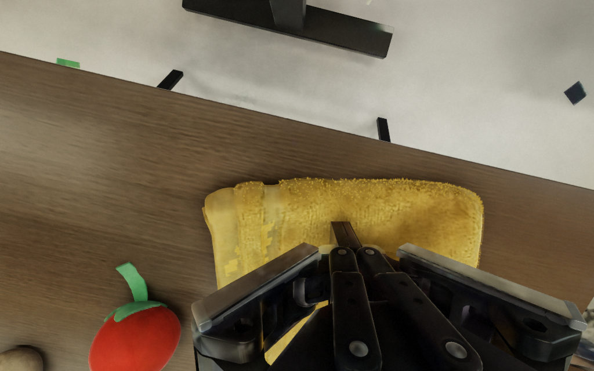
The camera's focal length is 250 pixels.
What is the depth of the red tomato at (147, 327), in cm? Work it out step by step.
Real span ≈ 5.2 cm
Edge pixels: (107, 315), (179, 338)
Span in the image = sqrt((179 - 107)^2 + (338 - 315)^2) = 76 px
Distance from the camera = focal length * real span / span in the image = 250 * 5.2 / 76 = 17.1 cm
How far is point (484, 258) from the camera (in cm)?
19.2
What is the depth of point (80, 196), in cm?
17.6
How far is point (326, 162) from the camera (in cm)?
17.2
